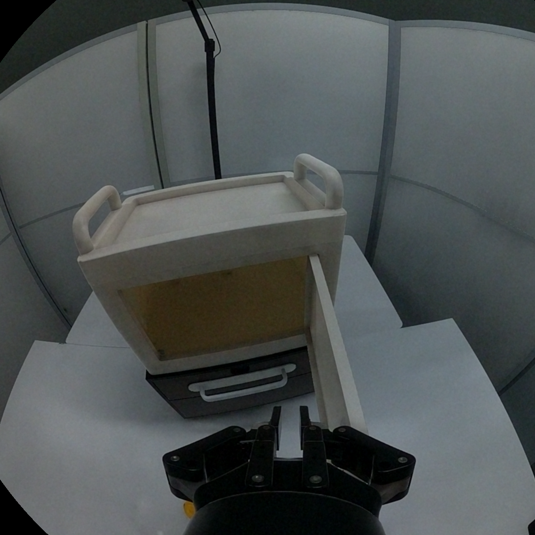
In the tool frame, the up-or-down offset from the tool line to the cream white cabinet at (277, 235) is 17.0 centimeters up.
In the tool frame, the up-or-down offset from the tool line to pixel (307, 196) is 24.9 centimeters up.
In the tool frame, the up-or-down offset from the tool line to pixel (185, 292) is 10.8 centimeters up.
In the tool frame, the up-or-down offset from the tool line to pixel (254, 244) is 16.0 centimeters up.
The left-right offset of the dark brown drawer cabinet at (203, 401) with respect to the end effector is 18.7 centimeters left.
Counting only the direction the gripper points, the dark brown drawer cabinet at (203, 401) is ahead of the jaw tips by 28.1 centimeters.
Taken left-right from the claw, pixel (254, 244) is located 4.2 centimeters left.
The distance from the camera to the cream white cabinet at (277, 235) is 28.2 centimeters.
